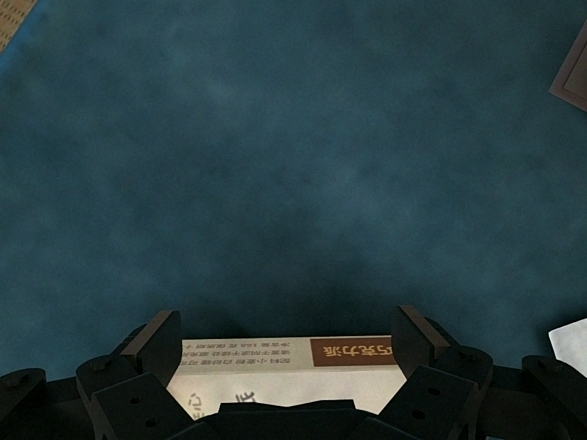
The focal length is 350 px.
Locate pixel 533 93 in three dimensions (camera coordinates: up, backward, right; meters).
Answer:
(0.065, -0.179, 0.123)

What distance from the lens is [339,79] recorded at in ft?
0.576

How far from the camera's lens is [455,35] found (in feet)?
0.571

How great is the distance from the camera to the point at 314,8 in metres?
0.171

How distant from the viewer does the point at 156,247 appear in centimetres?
18.4

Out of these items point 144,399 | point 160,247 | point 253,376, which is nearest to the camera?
point 144,399

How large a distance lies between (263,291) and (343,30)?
140mm

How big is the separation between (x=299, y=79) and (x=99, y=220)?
0.126 m

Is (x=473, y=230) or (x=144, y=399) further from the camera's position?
(x=473, y=230)

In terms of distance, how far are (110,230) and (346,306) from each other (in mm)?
131

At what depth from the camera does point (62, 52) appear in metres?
0.171

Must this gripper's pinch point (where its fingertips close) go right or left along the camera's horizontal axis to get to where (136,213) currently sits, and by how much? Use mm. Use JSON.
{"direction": "left", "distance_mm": 79}

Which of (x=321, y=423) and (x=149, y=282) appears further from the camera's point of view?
(x=149, y=282)

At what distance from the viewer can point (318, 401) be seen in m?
0.081

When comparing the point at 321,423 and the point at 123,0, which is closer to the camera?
the point at 321,423

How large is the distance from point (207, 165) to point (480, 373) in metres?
0.145

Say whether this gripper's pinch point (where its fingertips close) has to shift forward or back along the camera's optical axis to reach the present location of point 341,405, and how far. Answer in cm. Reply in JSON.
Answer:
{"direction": "back", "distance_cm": 6.8}

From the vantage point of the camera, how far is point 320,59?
174 millimetres

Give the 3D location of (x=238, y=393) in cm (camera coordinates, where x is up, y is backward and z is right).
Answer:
(-7.9, -15.9, -2.5)

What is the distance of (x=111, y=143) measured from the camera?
0.177 m

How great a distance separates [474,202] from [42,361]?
249 mm

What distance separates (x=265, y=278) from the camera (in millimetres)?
188

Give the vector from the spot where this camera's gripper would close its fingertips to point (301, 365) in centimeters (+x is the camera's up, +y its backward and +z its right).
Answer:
(-2.4, -1.6, 0.6)

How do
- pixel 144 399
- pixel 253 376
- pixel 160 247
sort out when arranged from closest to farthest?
pixel 144 399 → pixel 253 376 → pixel 160 247

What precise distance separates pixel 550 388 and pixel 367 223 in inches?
4.41

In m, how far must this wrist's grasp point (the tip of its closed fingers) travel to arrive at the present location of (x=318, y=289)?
0.045

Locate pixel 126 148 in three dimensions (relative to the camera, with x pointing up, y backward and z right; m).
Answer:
(0.037, -0.177, -0.085)
